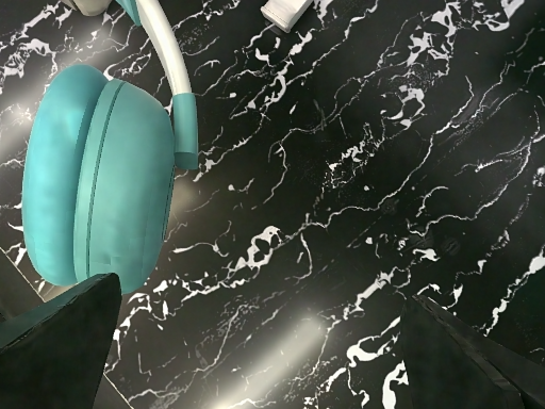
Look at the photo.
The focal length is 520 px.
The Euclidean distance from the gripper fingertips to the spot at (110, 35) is 44.9 cm.
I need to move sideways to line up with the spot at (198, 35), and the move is 8.4 cm left.
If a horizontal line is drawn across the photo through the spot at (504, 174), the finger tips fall below it.
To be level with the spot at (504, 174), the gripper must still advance 27.7 cm.
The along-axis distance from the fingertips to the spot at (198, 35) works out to 38.9 cm.
